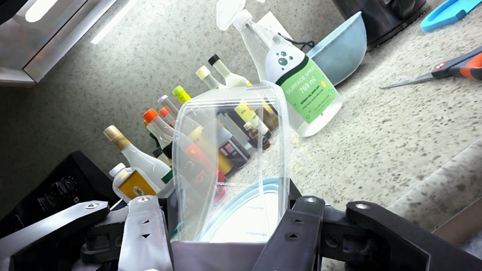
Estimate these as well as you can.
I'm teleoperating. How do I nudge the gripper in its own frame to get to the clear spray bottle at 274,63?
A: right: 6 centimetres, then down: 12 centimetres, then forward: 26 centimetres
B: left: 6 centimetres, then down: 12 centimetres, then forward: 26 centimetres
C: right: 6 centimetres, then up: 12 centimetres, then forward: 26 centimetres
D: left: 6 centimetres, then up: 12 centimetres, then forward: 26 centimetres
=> C: right: 6 centimetres, then up: 12 centimetres, then forward: 26 centimetres
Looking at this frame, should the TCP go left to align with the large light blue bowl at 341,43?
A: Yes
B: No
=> B: No
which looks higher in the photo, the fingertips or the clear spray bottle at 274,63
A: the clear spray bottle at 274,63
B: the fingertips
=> A: the clear spray bottle at 274,63
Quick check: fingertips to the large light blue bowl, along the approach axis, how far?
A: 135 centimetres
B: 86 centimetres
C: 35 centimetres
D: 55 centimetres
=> C: 35 centimetres
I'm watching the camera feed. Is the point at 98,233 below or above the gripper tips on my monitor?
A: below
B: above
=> A: below
